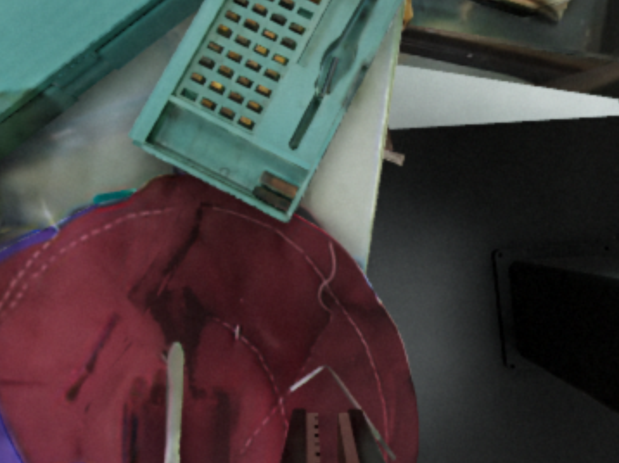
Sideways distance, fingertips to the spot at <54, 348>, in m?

left by 0.101

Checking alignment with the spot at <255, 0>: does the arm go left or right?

left

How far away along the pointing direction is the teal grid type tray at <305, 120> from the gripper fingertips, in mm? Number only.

37

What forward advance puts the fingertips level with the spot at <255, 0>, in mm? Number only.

29

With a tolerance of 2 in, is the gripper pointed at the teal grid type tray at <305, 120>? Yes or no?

no

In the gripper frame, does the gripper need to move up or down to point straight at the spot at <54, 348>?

up

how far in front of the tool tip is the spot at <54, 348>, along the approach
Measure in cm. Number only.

3.5

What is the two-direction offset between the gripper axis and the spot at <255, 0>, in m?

left by 0.026; up by 0.151

